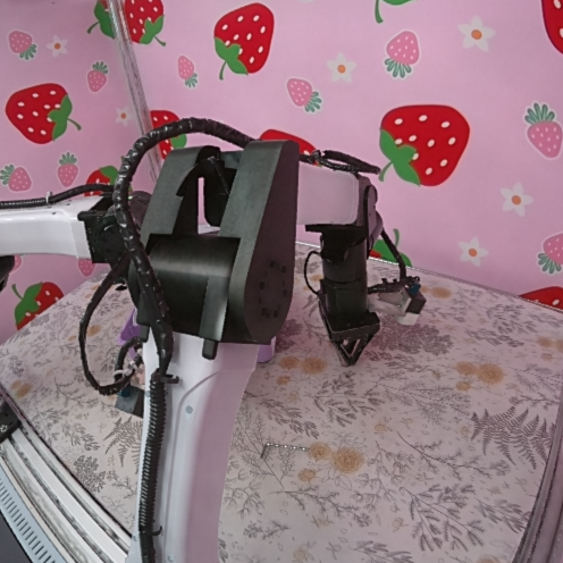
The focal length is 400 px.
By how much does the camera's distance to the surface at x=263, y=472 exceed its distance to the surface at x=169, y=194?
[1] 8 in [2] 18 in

[1]

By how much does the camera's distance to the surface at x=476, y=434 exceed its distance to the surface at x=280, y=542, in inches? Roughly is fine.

3 in

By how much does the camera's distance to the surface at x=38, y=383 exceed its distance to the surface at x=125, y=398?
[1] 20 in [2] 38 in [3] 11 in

[3]

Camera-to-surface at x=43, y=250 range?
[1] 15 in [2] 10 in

[1]

